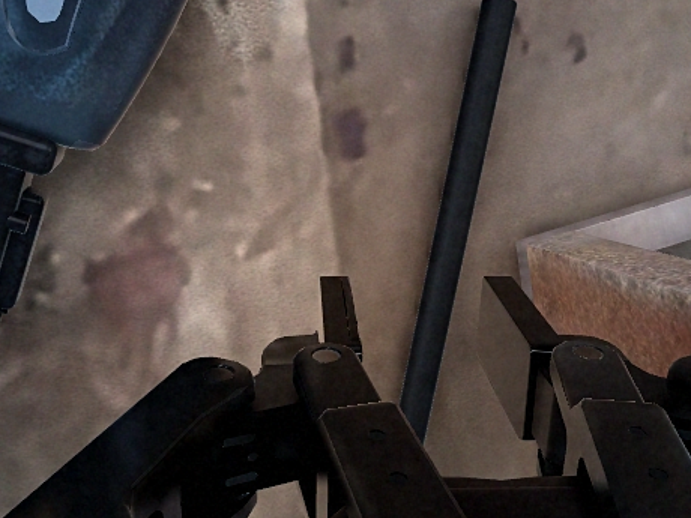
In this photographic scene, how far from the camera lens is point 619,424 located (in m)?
0.097

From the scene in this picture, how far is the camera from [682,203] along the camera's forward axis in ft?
1.093

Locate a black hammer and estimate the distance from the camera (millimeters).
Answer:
(484, 66), 287 millimeters

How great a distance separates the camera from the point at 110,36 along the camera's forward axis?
0.205 m

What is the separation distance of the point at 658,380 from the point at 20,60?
0.614 feet

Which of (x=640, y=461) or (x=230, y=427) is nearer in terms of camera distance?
(x=640, y=461)

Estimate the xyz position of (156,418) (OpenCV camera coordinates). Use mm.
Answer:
(-28, 24, 102)

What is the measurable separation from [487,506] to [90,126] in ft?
0.577

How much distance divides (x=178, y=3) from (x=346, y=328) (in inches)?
5.16

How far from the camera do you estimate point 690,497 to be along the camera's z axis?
0.274ft

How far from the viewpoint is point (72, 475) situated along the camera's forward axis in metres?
0.089

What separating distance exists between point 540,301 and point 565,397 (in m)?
0.206

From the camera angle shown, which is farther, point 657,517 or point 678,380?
point 678,380

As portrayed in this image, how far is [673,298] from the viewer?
9.20 inches

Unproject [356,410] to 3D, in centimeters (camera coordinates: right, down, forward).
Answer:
(0.2, 2.1, 9.9)

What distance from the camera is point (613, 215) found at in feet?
1.078

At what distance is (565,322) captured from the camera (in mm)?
298

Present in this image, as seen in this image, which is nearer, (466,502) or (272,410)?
(466,502)
